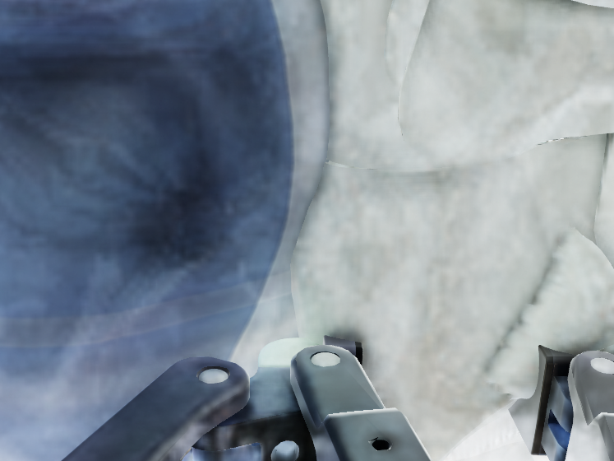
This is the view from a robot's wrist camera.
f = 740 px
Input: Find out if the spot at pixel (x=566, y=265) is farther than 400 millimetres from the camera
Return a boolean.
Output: False
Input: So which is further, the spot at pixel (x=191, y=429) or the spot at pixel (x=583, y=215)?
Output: The spot at pixel (x=583, y=215).
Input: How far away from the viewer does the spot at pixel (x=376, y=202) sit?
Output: Approximately 129 millimetres.
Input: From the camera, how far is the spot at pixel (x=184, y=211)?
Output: Approximately 115 millimetres.
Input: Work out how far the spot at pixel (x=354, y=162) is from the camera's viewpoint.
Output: Approximately 131 millimetres.
